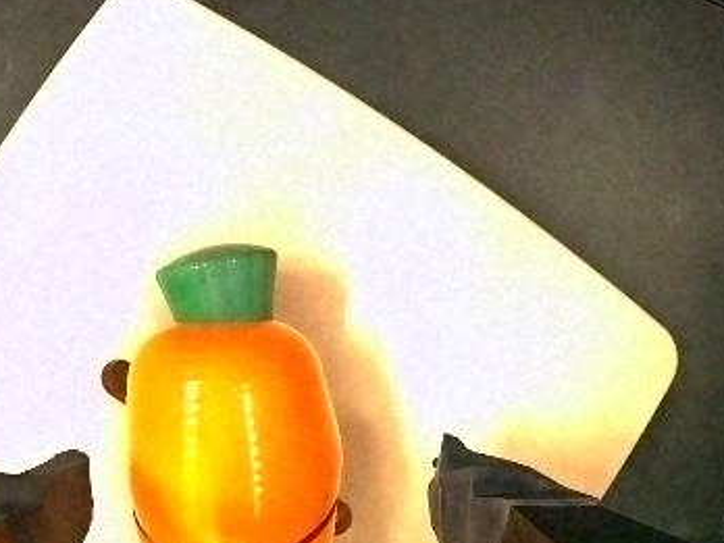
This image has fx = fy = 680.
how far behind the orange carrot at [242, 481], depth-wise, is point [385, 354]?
1.6 inches.
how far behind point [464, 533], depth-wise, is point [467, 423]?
1.8 inches.
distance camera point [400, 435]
5.3 inches.
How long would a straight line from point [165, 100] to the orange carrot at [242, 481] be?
3.1 inches.
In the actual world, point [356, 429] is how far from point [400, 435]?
0.4 inches.
